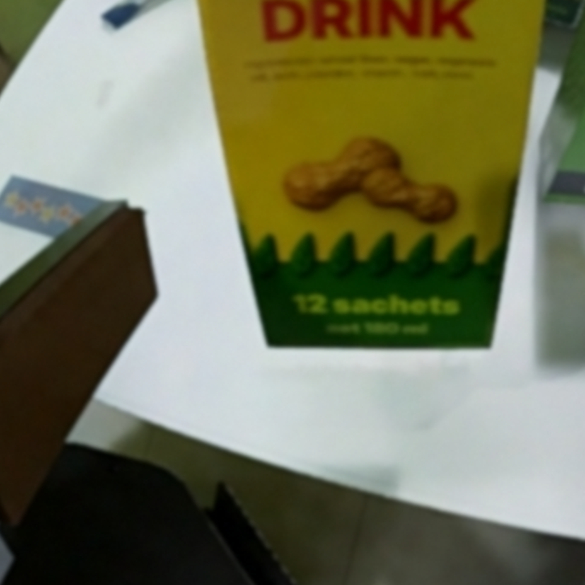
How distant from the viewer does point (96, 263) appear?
70 mm

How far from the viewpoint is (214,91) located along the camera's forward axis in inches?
3.37

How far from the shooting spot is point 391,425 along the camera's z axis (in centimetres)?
26.4

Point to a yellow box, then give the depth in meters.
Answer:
(369, 234), 0.104 meters

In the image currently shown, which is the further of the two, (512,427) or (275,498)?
(275,498)

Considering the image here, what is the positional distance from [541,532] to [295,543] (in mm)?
411

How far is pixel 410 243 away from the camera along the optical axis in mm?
104

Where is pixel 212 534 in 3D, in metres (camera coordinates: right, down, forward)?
(-0.103, 0.284, 0.665)

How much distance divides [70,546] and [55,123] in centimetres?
55.5

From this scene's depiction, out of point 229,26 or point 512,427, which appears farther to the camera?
point 512,427

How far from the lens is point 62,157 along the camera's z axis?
0.348m

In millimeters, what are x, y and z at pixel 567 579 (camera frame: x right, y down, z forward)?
(436, 490, 839)

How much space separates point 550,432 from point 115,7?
1.252 ft

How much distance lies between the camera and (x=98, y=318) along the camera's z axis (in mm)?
71

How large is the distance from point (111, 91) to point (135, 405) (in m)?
0.200

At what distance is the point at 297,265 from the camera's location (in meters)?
0.111

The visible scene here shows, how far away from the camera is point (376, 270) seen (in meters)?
0.110
